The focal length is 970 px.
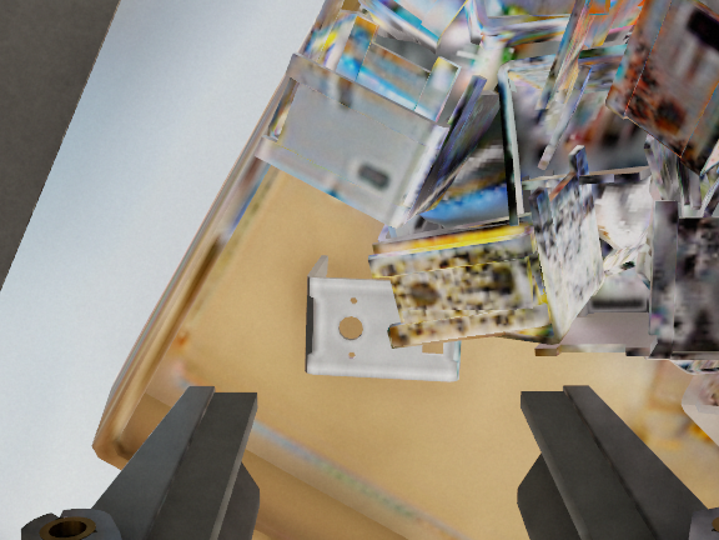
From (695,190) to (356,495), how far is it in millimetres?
122

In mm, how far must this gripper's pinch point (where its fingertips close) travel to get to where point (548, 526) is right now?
34

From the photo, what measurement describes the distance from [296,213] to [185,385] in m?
0.053

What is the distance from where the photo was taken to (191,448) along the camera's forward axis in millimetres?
144

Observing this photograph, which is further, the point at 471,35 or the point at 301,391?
the point at 301,391

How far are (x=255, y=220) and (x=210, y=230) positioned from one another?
0.110 feet

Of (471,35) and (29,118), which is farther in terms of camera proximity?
(29,118)

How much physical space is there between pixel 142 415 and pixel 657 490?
0.468 feet

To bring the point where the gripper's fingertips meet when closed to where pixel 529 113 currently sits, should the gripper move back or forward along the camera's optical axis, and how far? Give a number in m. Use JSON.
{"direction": "forward", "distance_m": 0.023}

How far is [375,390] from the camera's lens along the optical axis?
0.244 m

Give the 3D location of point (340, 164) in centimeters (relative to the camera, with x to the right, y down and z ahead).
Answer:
(-0.4, -2.0, 18.0)

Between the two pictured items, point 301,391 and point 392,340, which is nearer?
point 392,340

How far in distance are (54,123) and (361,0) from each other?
0.415 meters

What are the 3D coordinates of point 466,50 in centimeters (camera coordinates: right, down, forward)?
(2.1, -4.4, 19.2)

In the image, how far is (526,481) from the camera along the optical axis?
0.170m

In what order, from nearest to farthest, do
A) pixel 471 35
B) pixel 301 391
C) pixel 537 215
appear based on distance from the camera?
pixel 537 215
pixel 471 35
pixel 301 391

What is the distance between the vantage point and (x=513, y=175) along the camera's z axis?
0.591 ft

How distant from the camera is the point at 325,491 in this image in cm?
24.9

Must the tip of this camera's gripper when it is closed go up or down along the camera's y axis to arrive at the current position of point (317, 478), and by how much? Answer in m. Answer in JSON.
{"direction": "down", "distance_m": 0.022}

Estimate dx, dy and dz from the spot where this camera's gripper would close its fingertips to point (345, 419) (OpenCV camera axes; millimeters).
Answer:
(-9, 7, 73)

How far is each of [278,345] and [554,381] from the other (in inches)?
2.73

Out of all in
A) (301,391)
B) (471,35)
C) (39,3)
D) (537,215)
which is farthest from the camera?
(39,3)

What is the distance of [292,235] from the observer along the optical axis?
239mm

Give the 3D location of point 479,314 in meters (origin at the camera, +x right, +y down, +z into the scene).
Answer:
(0.023, 0.009, 0.187)

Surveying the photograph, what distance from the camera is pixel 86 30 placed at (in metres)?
0.555

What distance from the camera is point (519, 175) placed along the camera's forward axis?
196mm

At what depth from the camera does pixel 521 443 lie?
9.57 inches
